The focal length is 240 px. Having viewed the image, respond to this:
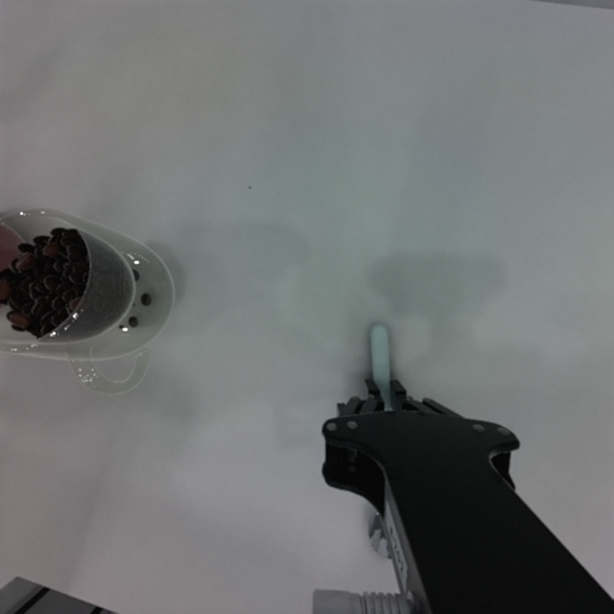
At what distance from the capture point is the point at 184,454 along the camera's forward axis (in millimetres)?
189

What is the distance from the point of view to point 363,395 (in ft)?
0.623

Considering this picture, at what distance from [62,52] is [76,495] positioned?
0.435 m

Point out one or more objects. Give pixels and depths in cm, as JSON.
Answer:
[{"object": "glass", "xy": [113, 317], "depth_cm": 14.7}, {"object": "dark brown coffee beans", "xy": [60, 293], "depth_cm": 15.2}]

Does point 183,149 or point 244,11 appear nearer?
point 183,149

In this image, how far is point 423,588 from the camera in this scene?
58mm

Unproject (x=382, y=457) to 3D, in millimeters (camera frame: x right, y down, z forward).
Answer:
(30, 61, 98)

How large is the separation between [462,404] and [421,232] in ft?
0.463

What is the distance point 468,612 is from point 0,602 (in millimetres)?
584

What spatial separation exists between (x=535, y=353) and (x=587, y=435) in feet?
0.212

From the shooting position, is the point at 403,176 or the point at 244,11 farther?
the point at 244,11

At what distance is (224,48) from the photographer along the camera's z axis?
0.828 feet

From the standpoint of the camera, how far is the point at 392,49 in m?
0.242

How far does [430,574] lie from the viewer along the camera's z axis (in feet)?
0.195

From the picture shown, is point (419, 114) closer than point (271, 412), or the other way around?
point (271, 412)

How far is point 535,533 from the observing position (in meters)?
0.069

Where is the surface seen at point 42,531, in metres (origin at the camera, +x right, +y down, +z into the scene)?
(-0.201, 0.170, 0.185)

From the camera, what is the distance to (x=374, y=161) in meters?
0.222
